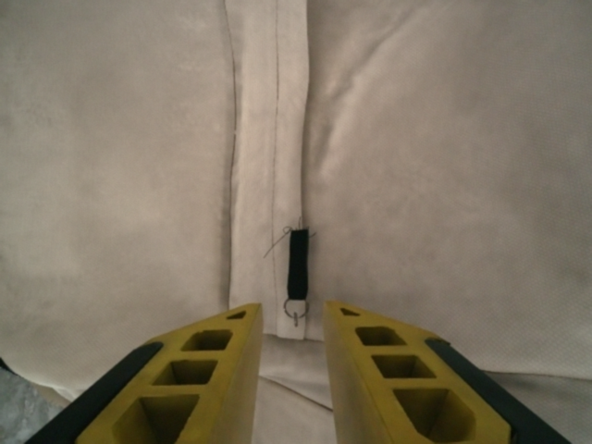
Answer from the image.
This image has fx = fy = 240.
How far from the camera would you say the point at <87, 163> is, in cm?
13.3 centimetres
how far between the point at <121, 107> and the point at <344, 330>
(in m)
0.162 metres
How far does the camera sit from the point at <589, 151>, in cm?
9.0 centimetres
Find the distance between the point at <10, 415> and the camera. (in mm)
144 millimetres
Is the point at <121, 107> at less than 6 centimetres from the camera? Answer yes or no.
No
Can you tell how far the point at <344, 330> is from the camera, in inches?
2.6 inches
